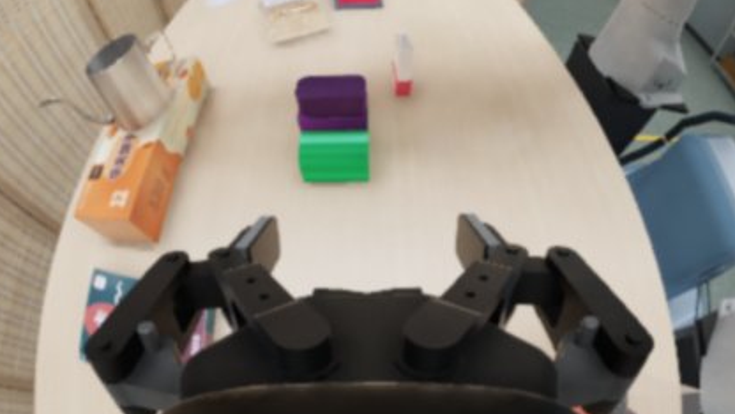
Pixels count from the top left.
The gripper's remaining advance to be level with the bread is 31.6 centimeters.
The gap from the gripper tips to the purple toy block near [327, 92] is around 14.1 centimeters.
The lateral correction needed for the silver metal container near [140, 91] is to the left.
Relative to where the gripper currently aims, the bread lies 10.6 centimeters to the left and 21.2 centimeters up.
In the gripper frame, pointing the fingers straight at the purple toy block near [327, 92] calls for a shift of 3.3 centimeters to the left and 6.8 centimeters up.
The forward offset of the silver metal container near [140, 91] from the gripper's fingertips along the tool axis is 11.8 centimeters.
